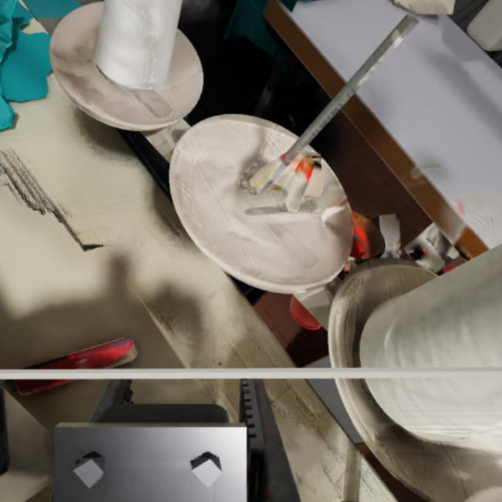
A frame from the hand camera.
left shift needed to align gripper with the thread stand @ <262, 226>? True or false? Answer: false
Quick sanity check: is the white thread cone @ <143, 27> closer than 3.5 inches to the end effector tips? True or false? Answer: false
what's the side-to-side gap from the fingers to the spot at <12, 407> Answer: left 3 inches
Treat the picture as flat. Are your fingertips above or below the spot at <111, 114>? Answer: below
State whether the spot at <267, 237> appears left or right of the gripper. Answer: right
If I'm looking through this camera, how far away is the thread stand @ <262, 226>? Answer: about 9 inches
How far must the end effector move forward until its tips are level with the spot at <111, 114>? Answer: about 6 inches
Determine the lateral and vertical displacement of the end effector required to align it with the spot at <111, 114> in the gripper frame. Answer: left 2 inches, up 4 inches
